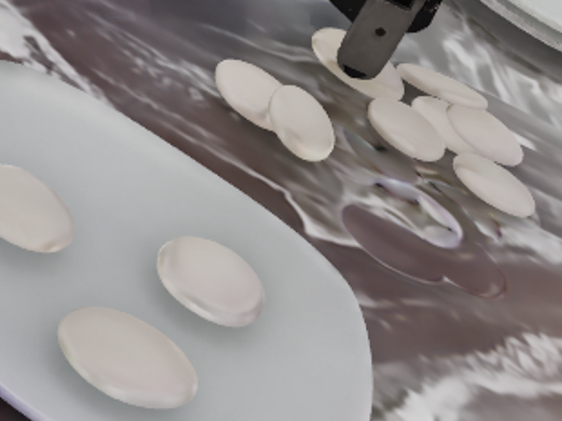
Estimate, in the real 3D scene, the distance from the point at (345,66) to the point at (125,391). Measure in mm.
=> around 318 mm
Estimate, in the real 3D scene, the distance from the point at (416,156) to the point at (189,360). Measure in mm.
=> around 251 mm
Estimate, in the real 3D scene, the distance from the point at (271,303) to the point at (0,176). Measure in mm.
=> around 110 mm
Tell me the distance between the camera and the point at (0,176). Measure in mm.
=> around 651 mm
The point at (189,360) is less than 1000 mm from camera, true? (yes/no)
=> yes
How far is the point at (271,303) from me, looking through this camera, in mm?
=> around 702 mm
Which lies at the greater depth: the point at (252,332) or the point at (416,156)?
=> the point at (416,156)
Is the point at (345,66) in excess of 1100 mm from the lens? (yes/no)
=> no
